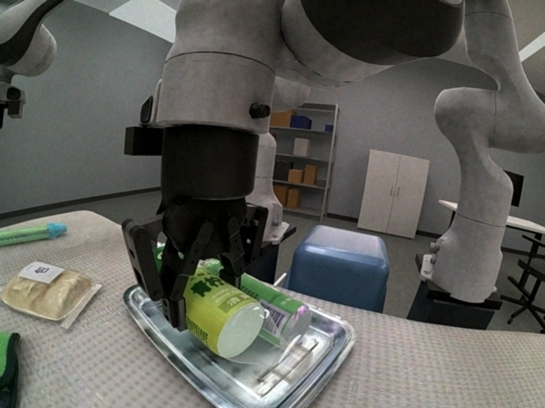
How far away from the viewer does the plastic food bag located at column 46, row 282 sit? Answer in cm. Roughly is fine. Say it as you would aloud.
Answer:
Nineteen centimetres
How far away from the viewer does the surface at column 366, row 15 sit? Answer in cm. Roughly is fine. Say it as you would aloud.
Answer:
Eight centimetres
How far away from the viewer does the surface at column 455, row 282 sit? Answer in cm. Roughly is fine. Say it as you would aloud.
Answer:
Thirty-four centimetres
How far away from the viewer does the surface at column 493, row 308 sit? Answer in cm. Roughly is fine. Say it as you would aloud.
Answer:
Thirty centimetres
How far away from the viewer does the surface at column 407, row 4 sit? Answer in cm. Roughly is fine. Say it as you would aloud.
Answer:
Seven centimetres
